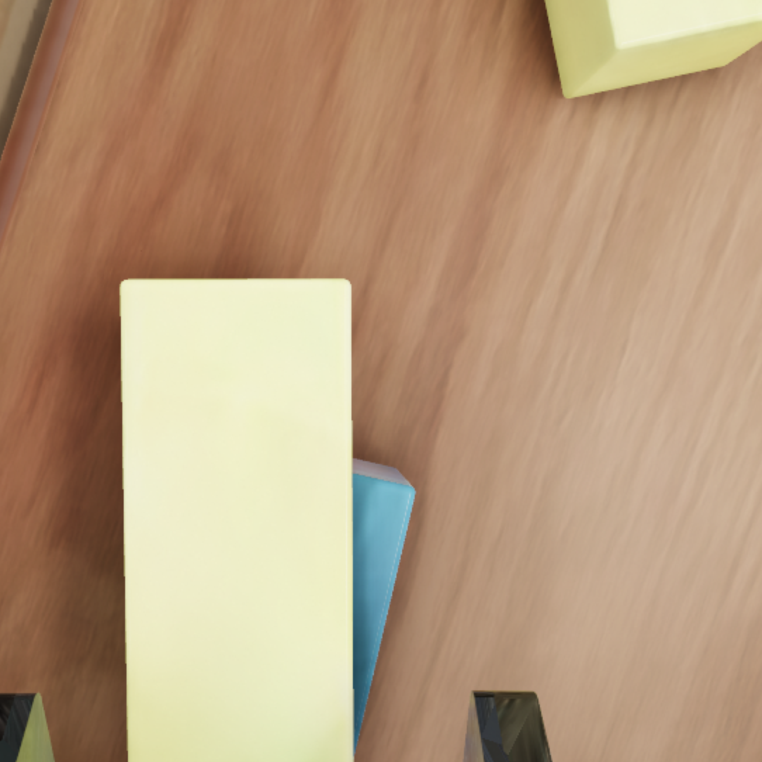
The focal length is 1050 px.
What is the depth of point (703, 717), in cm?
18.3
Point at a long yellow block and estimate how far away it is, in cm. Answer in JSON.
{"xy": [249, 622], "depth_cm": 13.5}
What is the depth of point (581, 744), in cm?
18.3
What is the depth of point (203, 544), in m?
0.14
